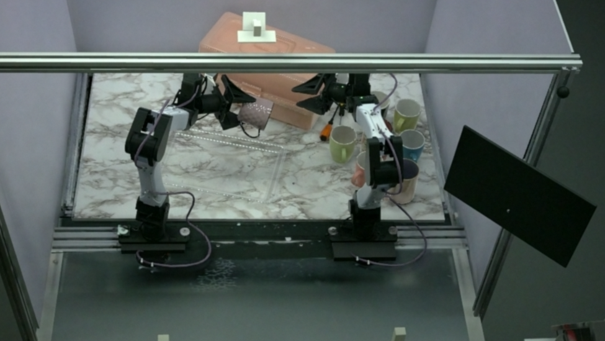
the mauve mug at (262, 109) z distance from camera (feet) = 9.2
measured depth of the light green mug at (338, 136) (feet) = 10.0
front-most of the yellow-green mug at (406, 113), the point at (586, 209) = point at (586, 209)
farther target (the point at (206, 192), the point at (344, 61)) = point at (206, 192)
